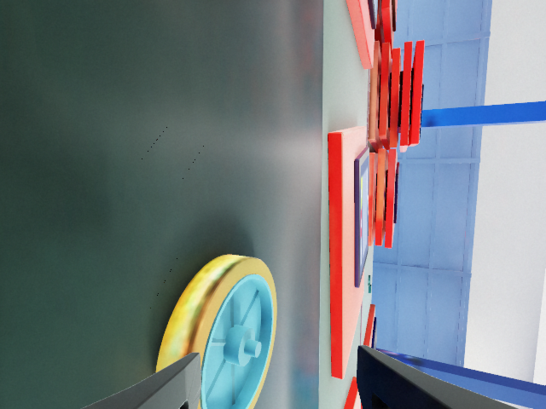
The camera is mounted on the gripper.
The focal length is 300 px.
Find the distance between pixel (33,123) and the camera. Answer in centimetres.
8.2 centimetres, roughly.
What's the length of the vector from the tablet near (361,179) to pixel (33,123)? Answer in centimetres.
~49.3 centimetres
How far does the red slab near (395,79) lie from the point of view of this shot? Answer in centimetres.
81.7 centimetres from the camera.
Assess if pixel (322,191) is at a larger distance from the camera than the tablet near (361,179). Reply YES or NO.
NO
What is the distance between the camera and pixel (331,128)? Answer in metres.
Its depth is about 0.421 metres.
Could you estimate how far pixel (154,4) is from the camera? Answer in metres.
Maybe 0.119 metres.
